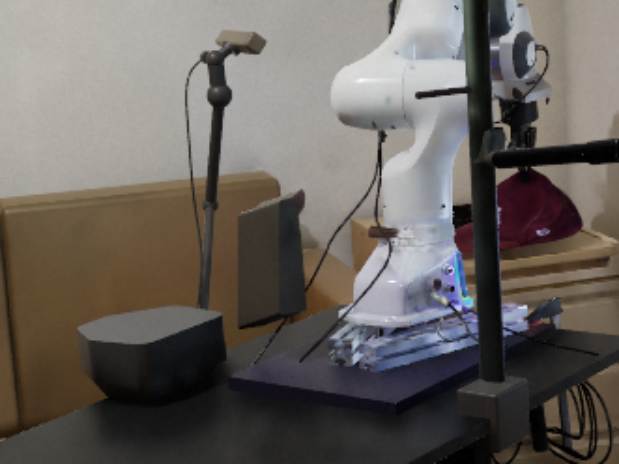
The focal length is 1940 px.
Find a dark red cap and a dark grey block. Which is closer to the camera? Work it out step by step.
Dark red cap: pixel (526, 204), depth ≈ 384.3 cm
Dark grey block: pixel (167, 345), depth ≈ 291.0 cm
Depths: 291.0 < 384.3
Closer to the camera: dark grey block
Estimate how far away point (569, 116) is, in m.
4.316
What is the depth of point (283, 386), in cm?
289.1
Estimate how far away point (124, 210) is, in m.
3.958
